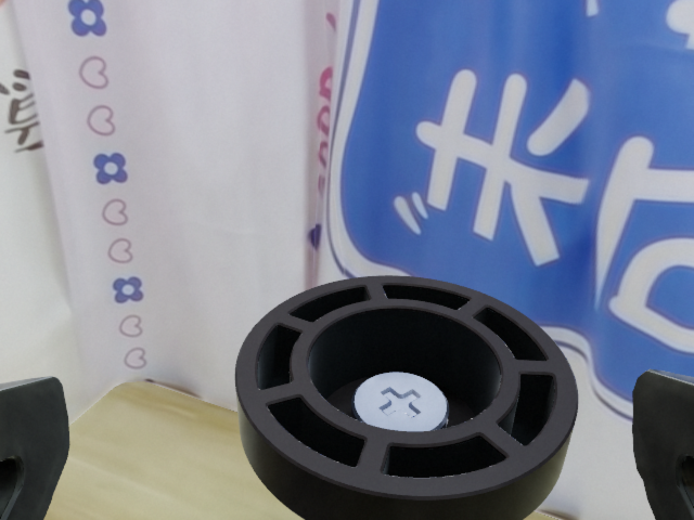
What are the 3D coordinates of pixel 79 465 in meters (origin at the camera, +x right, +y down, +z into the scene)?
(-0.258, 0.198, 0.587)

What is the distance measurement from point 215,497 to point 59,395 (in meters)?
0.51

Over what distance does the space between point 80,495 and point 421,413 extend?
55.3 cm

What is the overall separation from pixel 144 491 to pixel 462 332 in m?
0.53

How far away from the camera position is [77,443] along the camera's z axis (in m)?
0.61

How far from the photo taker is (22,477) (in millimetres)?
85

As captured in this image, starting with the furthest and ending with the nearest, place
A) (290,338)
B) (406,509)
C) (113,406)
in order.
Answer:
1. (113,406)
2. (290,338)
3. (406,509)

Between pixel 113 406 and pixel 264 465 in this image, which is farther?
pixel 113 406

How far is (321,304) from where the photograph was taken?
0.395 ft

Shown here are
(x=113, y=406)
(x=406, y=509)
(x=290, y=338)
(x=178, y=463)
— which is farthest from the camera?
(x=113, y=406)

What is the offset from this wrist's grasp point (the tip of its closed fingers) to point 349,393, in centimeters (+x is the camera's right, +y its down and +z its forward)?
(0.0, 0.2, 1.9)

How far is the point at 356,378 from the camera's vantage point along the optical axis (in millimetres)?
121

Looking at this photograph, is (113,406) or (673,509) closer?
(673,509)

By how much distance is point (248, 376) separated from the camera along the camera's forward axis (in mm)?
98

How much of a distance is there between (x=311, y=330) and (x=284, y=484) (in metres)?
0.03

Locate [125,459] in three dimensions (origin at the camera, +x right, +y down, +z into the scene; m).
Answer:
(-0.217, 0.195, 0.594)

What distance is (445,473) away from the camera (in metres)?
0.09

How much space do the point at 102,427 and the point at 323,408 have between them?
0.61 metres

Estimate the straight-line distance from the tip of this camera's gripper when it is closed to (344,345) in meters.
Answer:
0.02

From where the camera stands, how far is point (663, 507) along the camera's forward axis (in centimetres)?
8.8

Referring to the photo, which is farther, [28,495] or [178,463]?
[178,463]

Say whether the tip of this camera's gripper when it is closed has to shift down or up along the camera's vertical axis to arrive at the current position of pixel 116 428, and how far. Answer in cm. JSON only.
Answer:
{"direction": "down", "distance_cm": 15.1}

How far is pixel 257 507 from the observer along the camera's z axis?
21.57 inches

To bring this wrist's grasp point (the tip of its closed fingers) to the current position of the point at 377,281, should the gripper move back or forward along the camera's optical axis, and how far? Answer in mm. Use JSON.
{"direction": "forward", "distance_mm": 26}

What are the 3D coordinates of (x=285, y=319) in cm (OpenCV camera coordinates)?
(-1.1, 1.1, 11.2)

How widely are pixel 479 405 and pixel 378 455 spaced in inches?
1.35

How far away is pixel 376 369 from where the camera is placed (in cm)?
12.2
